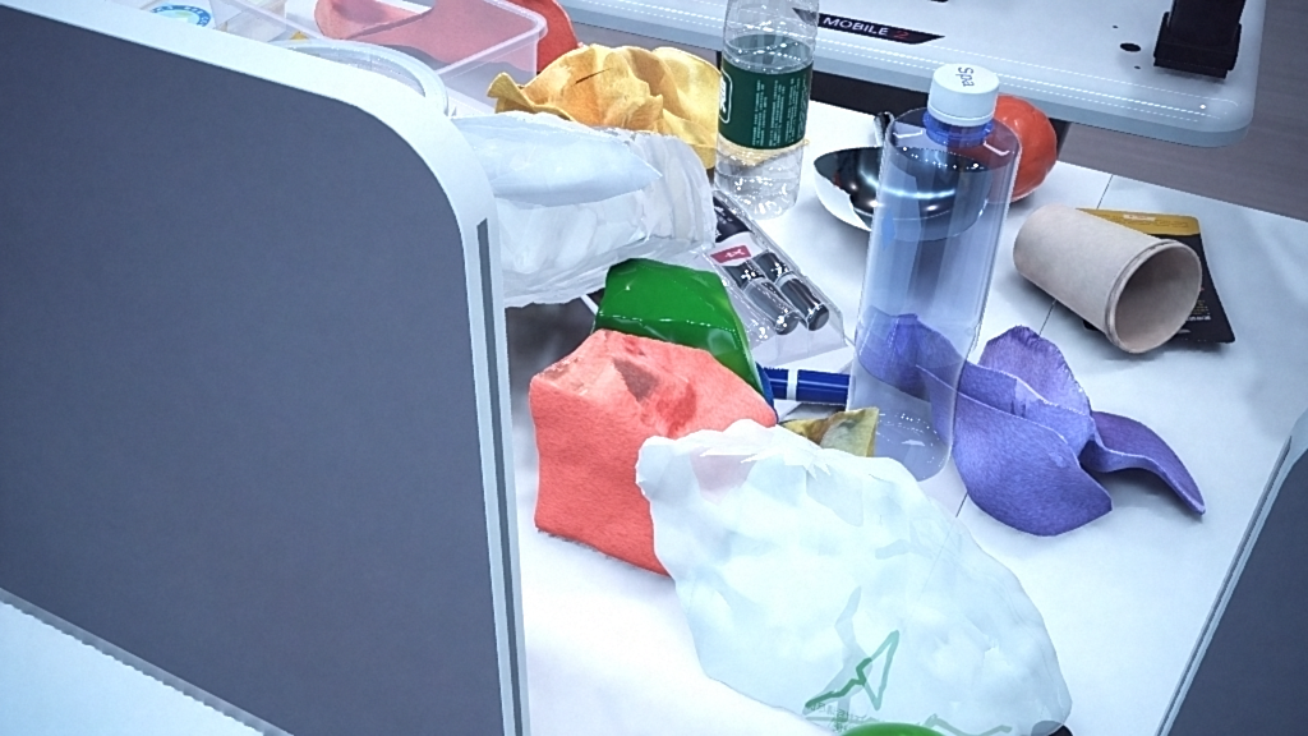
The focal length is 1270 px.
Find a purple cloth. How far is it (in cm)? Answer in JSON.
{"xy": [1040, 429], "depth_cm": 63.4}
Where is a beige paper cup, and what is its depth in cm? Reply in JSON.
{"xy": [1063, 268], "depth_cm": 79.1}
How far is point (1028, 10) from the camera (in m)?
1.240
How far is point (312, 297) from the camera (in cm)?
36.6
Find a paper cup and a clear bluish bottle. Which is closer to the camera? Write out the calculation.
Paper cup: pixel (1134, 323), depth ~ 80.2 cm
Clear bluish bottle: pixel (922, 348), depth ~ 63.4 cm
Comparison: 63.4 < 80.2
Closer to the camera: clear bluish bottle
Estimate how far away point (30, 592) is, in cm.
58.4
